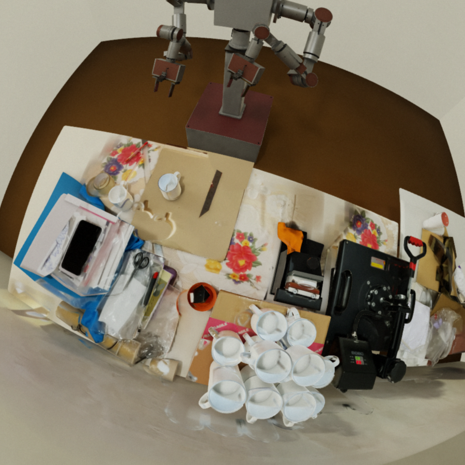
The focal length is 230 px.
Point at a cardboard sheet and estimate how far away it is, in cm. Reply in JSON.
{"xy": [171, 217], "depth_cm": 93.2}
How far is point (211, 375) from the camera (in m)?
0.47
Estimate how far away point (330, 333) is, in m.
0.71
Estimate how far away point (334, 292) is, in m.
0.75
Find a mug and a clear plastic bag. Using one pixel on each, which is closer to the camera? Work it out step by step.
Mug: at (166, 185), depth: about 95.3 cm
Clear plastic bag: at (118, 322), depth: about 73.5 cm
Depths: 73.5 < 95.3
Closer to the camera: clear plastic bag
